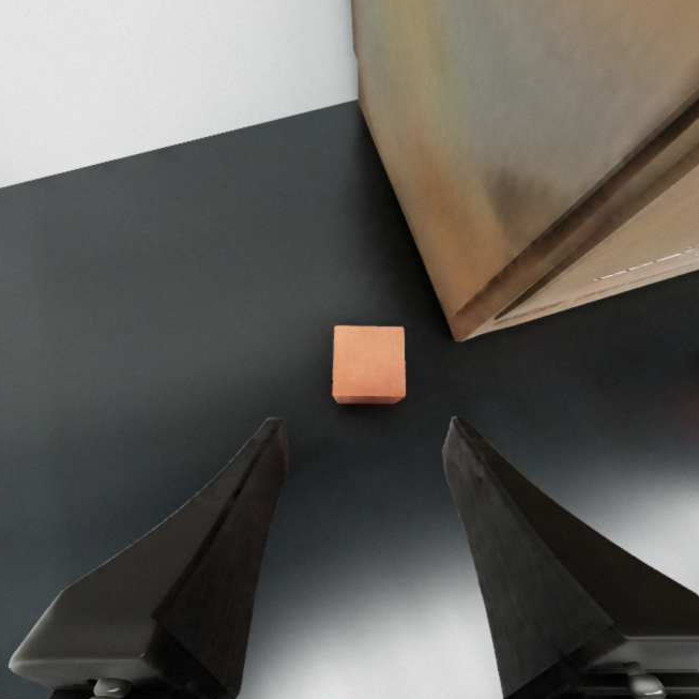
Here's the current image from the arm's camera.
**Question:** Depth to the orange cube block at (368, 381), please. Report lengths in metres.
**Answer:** 0.128

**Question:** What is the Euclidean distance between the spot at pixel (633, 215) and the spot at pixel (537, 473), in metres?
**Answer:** 0.137

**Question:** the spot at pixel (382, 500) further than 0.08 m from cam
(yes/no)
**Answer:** Yes.

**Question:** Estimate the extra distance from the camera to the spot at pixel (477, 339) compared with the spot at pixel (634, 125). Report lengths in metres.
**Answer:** 0.114

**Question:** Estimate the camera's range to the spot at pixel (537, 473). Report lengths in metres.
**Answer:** 0.146

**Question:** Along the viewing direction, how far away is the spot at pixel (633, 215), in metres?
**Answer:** 0.063

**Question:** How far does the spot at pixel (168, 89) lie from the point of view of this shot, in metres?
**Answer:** 0.193

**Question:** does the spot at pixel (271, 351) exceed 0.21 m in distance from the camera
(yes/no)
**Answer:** No.

